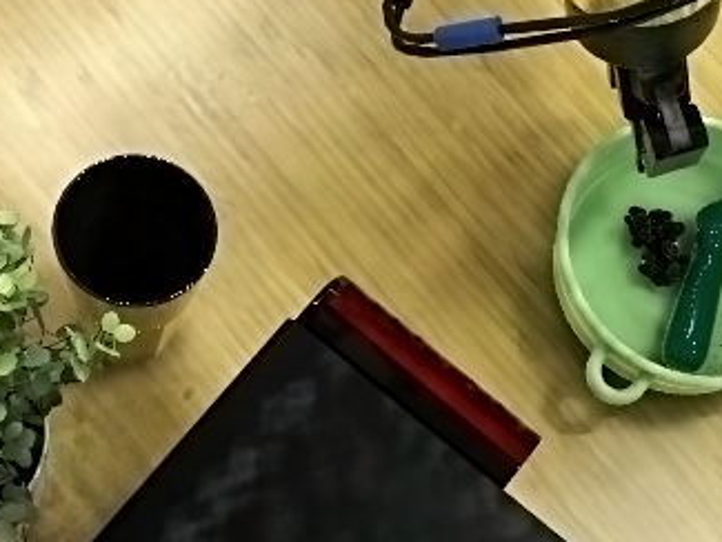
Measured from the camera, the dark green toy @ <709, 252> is 1.014 m away.
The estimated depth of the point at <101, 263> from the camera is 0.958 m.
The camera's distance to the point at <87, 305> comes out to 0.867 m.
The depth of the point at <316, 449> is 0.671 m.
